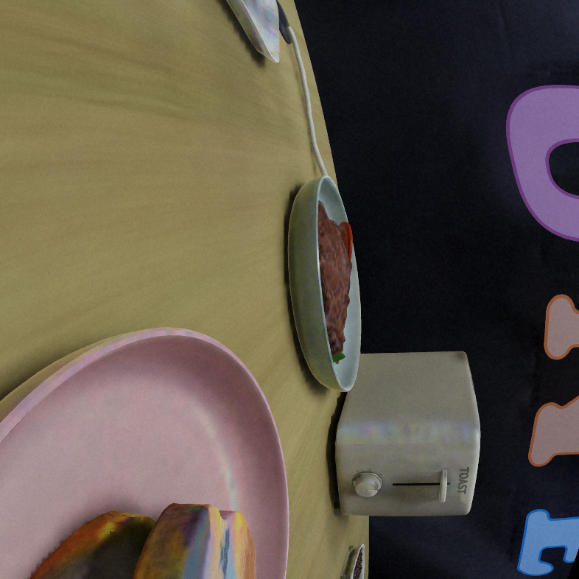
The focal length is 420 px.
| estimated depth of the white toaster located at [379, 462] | 40 cm |
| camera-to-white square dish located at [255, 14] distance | 35 cm |
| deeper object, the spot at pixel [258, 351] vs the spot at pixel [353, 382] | The spot at pixel [353, 382] |
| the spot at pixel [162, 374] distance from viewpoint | 15 cm |
